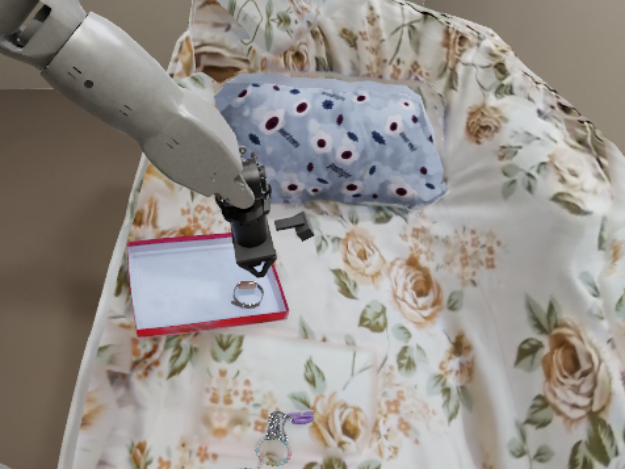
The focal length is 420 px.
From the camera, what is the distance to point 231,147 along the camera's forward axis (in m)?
0.527

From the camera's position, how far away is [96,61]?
37.4 centimetres

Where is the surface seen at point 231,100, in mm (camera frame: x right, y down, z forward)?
(-186, -326, 959)

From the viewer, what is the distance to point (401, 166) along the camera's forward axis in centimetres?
100.8

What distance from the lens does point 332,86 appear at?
1000mm

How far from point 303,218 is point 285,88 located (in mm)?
425

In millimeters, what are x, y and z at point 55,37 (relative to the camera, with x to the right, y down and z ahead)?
(-257, -215, 344)

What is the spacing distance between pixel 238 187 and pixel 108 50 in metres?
0.249

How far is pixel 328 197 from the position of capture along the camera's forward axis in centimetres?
105.7

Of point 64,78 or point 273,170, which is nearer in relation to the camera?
point 64,78

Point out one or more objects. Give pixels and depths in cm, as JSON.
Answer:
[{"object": "shallow rectangular tray", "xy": [179, 271], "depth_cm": 81.2}]

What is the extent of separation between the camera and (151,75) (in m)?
0.427

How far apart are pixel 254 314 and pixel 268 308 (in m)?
0.034

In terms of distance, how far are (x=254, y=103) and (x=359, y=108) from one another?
252mm

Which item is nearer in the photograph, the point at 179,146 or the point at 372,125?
the point at 179,146

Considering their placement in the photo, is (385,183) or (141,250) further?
(385,183)

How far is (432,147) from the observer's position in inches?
40.15

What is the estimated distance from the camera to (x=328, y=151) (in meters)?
0.968
